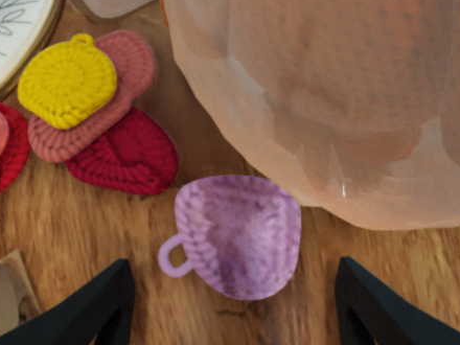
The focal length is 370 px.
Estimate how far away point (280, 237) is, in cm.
12.5
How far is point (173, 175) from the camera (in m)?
0.14
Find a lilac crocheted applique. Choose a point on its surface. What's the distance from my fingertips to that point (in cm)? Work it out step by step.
Where the fingertips would meet: pixel (234, 275), depth ≈ 10.8 cm
Lilac crocheted applique: pixel (256, 220), depth ≈ 12.8 cm
Ahead = object depth - fingertip depth = 12.8 - 10.8 = 2.0 cm
Right of the fingertips ≈ 0.9 cm
Down from the fingertips ≈ -1.4 cm
Straight-line distance = sqrt(ahead^2 + right^2 + down^2) = sqrt(2.0^2 + 0.9^2 + (-1.4)^2) = 2.6 cm
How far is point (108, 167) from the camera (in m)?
0.14
